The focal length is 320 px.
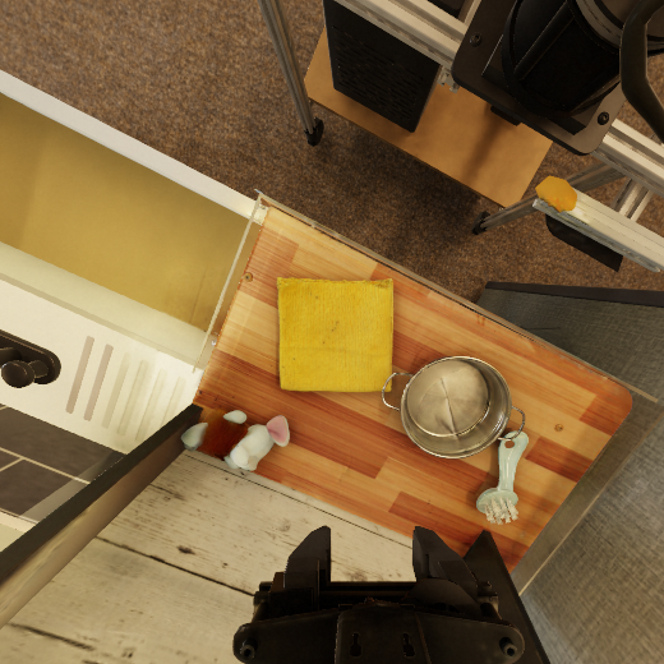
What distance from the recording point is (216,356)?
31.2 centimetres

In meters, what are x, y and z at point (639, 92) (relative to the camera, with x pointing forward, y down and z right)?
(0.161, -0.118, 0.155)

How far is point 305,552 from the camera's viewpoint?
0.141 metres

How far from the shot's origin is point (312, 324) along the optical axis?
289 mm

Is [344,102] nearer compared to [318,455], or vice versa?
[318,455]

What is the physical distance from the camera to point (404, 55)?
1.401 ft

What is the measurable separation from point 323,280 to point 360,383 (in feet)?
0.324

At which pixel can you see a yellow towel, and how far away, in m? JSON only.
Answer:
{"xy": [313, 342], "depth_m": 0.291}

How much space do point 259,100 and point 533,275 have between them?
2.434 feet

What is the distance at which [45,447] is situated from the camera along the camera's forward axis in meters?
0.308

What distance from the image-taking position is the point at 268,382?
312 millimetres

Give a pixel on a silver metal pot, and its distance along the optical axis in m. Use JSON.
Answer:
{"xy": [467, 406], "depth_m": 0.297}

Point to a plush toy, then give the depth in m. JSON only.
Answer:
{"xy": [244, 451], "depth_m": 0.289}

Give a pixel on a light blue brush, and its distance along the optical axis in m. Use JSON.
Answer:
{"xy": [493, 501], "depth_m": 0.288}

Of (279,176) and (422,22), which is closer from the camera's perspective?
(422,22)

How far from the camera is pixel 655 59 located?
68.9cm

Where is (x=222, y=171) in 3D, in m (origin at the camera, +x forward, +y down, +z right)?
(0.801, -0.355, -0.242)

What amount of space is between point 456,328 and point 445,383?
0.053 meters

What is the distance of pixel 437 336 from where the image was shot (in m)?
0.292

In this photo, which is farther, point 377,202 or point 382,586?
point 377,202

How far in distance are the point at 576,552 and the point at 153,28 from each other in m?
1.160
